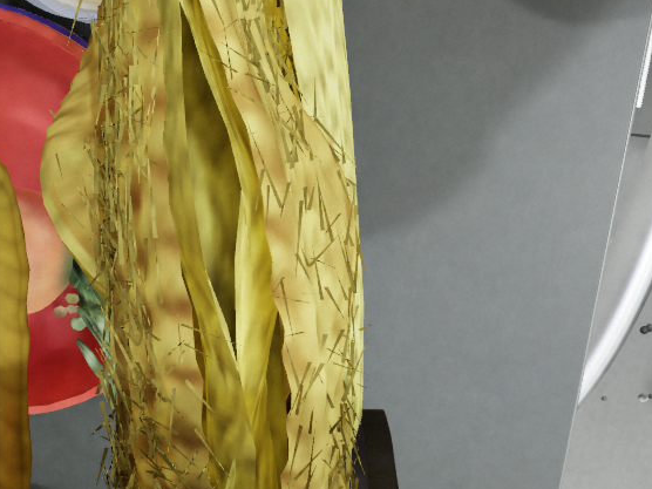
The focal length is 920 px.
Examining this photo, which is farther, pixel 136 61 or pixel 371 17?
pixel 371 17

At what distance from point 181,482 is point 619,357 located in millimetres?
1235

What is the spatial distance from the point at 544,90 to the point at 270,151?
0.24m

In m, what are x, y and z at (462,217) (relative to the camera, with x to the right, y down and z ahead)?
(0.049, -0.010, 0.328)

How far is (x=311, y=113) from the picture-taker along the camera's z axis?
4.98 inches

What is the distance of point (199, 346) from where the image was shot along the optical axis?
0.420ft

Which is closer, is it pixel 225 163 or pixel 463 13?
pixel 225 163

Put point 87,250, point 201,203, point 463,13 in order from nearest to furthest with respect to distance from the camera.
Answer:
point 201,203
point 87,250
point 463,13

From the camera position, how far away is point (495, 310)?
0.34 metres

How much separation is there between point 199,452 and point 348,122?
73mm

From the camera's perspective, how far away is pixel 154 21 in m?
0.09

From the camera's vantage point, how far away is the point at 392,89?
316mm

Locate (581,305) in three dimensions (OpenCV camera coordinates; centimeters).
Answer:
(9.2, 2.2, 33.3)

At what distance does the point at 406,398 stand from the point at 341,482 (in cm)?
23.3

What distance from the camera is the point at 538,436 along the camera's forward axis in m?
0.35

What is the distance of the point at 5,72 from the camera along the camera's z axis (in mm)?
323

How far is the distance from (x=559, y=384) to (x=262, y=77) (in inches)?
10.91

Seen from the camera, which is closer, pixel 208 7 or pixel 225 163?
pixel 208 7

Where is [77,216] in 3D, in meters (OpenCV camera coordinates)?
(-0.041, -0.005, 0.151)

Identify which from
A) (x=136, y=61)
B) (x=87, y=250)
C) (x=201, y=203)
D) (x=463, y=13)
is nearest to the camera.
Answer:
(x=136, y=61)

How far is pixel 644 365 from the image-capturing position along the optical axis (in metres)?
1.25

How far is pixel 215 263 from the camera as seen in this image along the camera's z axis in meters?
0.11

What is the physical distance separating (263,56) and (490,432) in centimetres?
27.2
